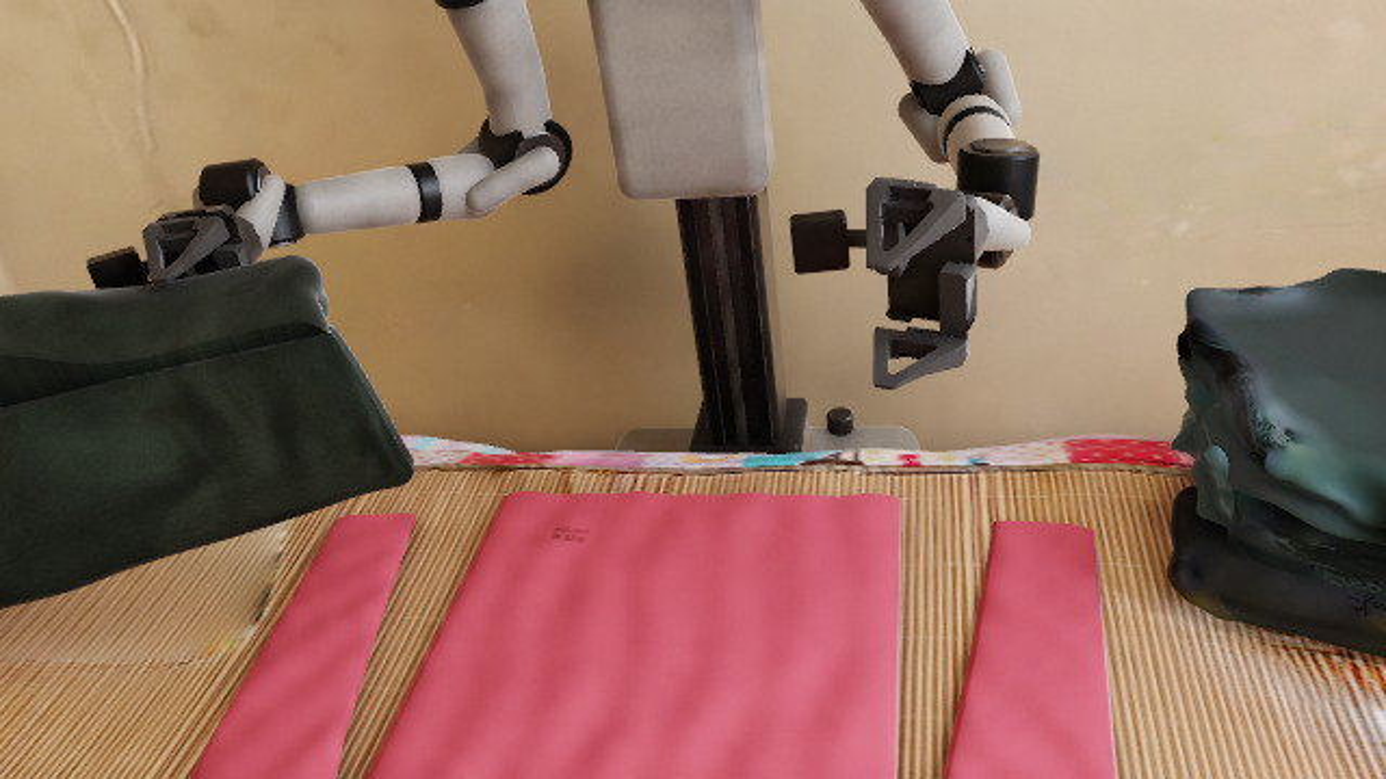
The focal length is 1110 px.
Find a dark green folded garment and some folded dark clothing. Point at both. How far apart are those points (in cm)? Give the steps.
Dark green folded garment: pixel (191, 377), depth ≈ 80.4 cm
Folded dark clothing: pixel (1287, 542), depth ≈ 78.3 cm
Difference in the image plane ≈ 79.1 cm
Depth difference = 80.4 - 78.3 = 2.1 cm
Straight-line distance = √(difference in the image plane² + depth difference²) = √(79.1² + 2.1²) = 79.1 cm
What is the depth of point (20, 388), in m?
0.803
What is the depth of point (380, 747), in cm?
82.7
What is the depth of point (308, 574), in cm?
100.6
